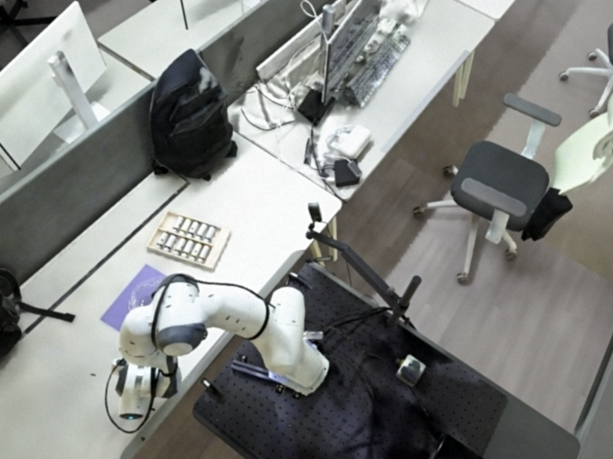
the wooden tray seen at (219,236) range from camera:
2.0 meters
depth of the white electronic gadget:
2.3 meters
the black backpack seen at (186,84) real-world length:
0.5 meters
distance the white electronic gadget seen at (358,139) to the wooden tray seen at (219,236):
0.8 meters
